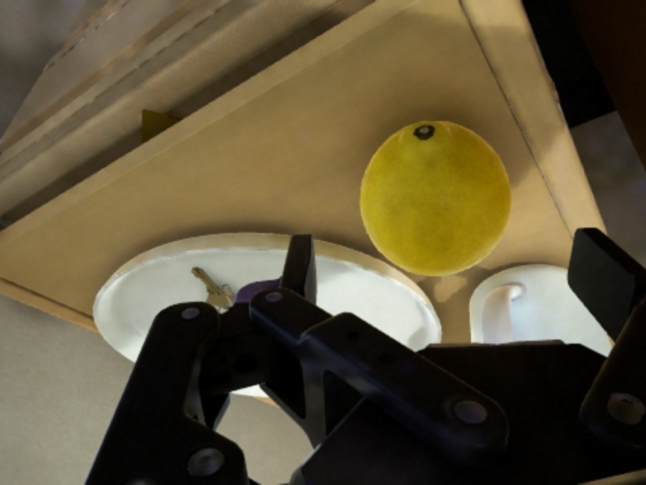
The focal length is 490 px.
1. Need depth of the yellow lemon at pixel (425,200) from the camera. Use inches.
7.5 inches
2. Of the point at (470,146) and the point at (622,205), is the latter farther from the camera?
Yes
3. What depth does the camera see the point at (560,473) at? Use inches.
2.8 inches
4. Relative to the camera, is the point at (97,7) nearer than the point at (400,278)?
No
5. What distance is the point at (6,270) from the camera at? Use inches.
14.1 inches
6. How far into the scene is the point at (271,182), counting from the camera? Use inches.
10.7 inches
